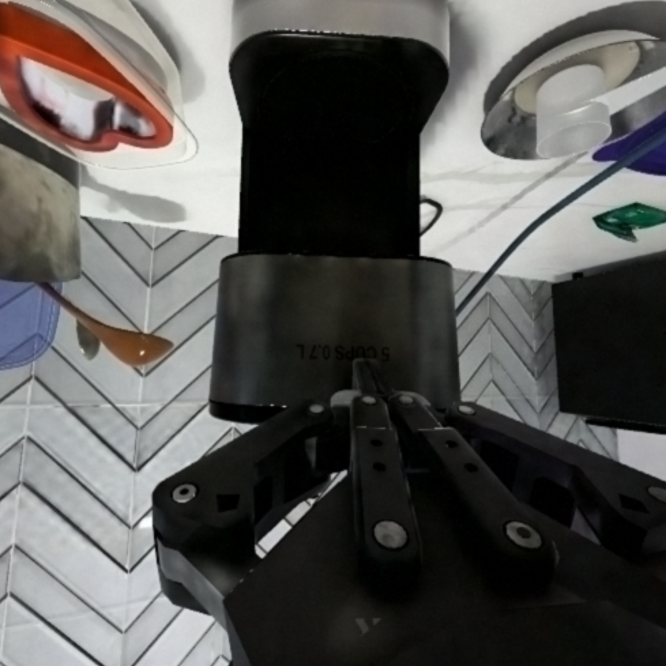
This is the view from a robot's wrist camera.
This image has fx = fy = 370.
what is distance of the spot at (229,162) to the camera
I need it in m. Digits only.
0.410
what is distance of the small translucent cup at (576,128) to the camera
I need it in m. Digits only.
0.310
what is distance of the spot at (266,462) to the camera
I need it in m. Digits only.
0.098
